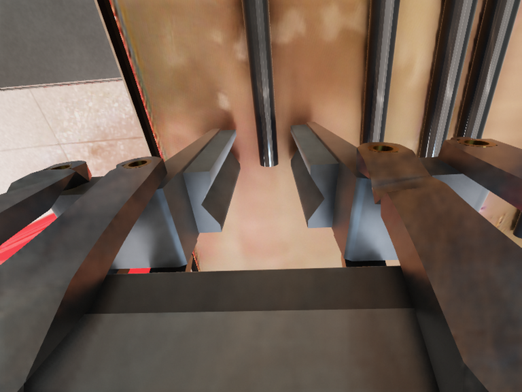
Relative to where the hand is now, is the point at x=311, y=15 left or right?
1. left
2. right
2
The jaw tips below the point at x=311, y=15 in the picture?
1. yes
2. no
1
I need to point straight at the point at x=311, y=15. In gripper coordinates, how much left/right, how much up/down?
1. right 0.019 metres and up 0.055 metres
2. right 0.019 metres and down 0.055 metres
1
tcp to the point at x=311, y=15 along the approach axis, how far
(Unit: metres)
0.006 metres
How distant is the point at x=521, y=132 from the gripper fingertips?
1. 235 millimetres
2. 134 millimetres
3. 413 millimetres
2
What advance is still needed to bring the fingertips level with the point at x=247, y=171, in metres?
0.006 metres
